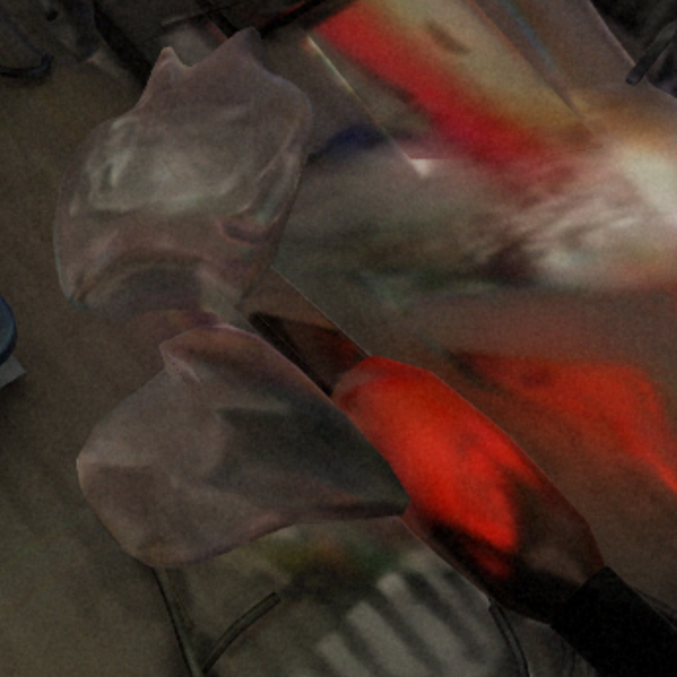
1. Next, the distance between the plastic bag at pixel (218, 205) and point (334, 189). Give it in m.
0.152
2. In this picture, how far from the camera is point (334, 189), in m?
1.052
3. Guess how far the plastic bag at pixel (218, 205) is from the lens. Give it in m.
0.910
